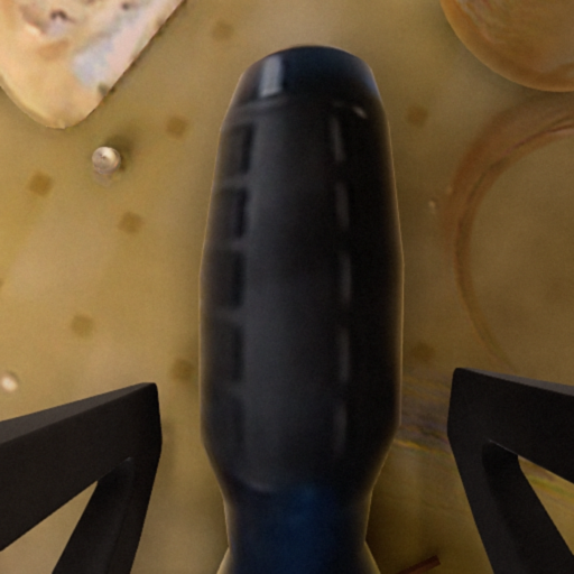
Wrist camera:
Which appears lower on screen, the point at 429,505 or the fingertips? the point at 429,505
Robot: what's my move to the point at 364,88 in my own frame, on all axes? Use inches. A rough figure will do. 0 right, 2 up, 0 forward
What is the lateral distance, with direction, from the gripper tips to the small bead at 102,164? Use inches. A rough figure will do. 2 left
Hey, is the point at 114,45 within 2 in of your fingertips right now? no
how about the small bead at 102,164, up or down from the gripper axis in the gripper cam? up
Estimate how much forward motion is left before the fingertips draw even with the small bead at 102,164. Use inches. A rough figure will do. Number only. 1
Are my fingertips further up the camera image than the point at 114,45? no
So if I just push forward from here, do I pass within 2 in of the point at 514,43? no
